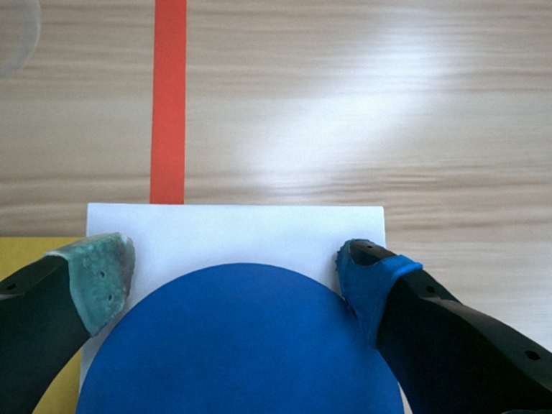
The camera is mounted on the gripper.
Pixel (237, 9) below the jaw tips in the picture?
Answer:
no
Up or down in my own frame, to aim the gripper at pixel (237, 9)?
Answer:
up
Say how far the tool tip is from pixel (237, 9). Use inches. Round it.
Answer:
7 inches
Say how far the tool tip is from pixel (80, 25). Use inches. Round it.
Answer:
8 inches
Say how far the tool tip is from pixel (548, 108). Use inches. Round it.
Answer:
9 inches
